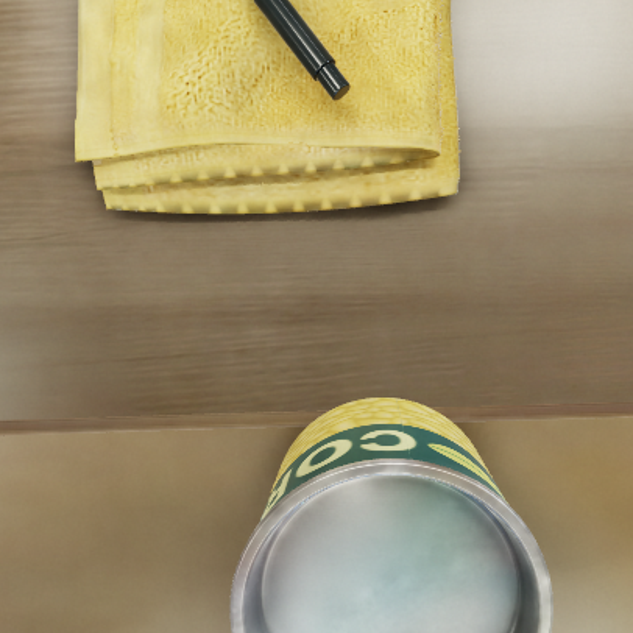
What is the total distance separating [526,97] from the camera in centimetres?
27.9

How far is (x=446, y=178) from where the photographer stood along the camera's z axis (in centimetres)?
27.2

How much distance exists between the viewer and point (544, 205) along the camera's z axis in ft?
0.926

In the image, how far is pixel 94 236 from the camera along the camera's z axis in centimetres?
30.2

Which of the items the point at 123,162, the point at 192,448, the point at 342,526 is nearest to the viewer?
the point at 342,526

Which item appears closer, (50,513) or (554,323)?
(50,513)

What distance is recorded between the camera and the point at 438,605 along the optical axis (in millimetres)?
121

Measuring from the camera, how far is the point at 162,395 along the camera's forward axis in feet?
1.006

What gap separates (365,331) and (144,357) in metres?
0.116

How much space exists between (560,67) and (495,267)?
0.101 m

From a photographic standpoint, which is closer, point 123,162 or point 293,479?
point 293,479

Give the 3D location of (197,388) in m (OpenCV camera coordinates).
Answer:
(-0.061, 0.038, 0.305)

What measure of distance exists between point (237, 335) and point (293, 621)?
7.43 inches

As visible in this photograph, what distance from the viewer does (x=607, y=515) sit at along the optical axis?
165 mm

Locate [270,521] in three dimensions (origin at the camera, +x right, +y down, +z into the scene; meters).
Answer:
(-0.009, 0.041, 0.114)

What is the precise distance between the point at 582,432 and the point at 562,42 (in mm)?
205

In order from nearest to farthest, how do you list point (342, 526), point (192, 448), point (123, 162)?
point (342, 526) → point (192, 448) → point (123, 162)

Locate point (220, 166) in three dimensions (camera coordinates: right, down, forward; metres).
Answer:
(-0.044, -0.071, 0.279)

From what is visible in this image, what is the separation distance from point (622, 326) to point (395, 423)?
0.659 feet

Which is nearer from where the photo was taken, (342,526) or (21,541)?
(342,526)

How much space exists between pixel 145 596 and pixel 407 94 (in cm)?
22.2

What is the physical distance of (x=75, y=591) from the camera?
0.591 feet

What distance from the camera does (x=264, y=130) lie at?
27.7 cm
